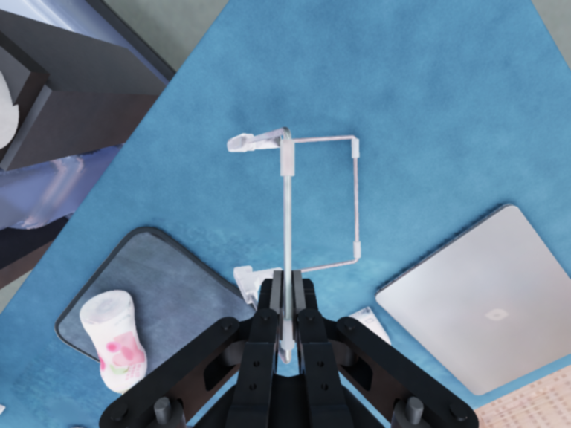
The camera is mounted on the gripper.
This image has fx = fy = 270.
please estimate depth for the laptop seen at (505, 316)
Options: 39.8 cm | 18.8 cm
39.8 cm
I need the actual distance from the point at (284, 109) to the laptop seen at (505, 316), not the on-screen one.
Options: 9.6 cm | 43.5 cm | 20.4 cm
43.5 cm
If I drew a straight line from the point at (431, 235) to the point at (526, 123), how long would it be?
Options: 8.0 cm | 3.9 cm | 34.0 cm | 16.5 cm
16.5 cm
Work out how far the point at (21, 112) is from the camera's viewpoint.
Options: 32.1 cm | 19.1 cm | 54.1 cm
32.1 cm
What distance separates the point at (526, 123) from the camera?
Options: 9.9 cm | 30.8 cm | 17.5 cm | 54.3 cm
30.8 cm
